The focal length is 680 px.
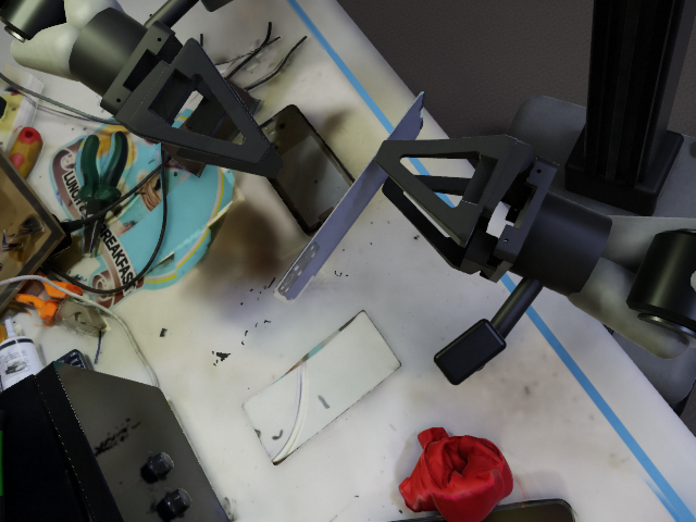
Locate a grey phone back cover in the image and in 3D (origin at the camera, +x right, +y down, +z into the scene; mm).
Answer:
[320,245], at (-18, -10, 441)

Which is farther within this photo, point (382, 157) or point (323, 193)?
point (323, 193)

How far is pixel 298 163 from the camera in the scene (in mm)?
767

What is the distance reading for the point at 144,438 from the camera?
0.591m

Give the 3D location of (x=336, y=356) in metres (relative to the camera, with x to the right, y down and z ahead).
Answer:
(-0.011, 0.094, 0.670)

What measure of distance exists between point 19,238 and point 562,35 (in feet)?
4.312

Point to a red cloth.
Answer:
(464, 472)

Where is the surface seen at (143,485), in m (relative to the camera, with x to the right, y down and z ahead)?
(-0.162, 0.178, 0.538)

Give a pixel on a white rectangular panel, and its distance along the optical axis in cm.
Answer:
(358, 340), 67.0 cm

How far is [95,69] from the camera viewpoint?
0.446 metres

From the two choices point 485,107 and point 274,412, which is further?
point 485,107

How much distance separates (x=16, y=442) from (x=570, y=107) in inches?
44.10

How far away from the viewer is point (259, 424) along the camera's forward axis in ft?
2.178

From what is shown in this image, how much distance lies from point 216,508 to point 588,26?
1.420 meters

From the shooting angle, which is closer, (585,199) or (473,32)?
(585,199)

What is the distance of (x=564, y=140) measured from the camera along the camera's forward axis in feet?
4.178

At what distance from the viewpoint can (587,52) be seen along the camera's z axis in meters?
1.568

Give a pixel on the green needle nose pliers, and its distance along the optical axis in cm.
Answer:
(97, 197), 82.1 cm

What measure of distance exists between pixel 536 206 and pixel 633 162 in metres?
0.742

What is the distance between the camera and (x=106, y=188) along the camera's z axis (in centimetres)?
81.6

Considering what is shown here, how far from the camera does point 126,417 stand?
590mm
